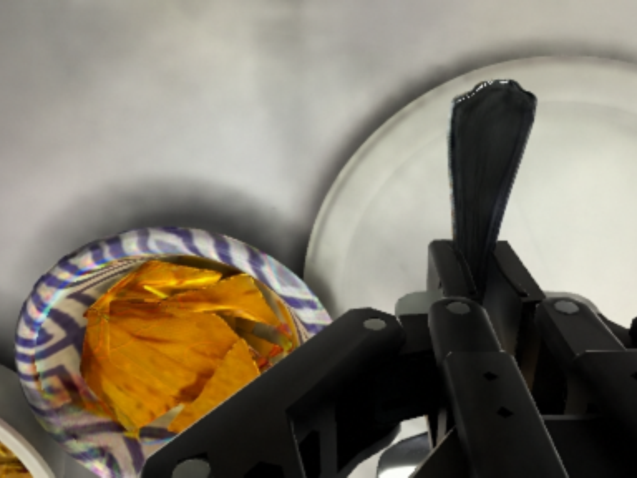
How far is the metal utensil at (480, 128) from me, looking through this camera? About 0.14 m from the camera.
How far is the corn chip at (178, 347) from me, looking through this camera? About 0.29 m from the camera.
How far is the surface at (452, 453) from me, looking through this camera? About 0.09 m from the camera.
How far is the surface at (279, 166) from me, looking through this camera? About 0.27 m from the camera.
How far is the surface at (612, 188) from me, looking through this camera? About 0.27 m from the camera.
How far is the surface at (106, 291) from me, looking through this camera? About 0.29 m from the camera.
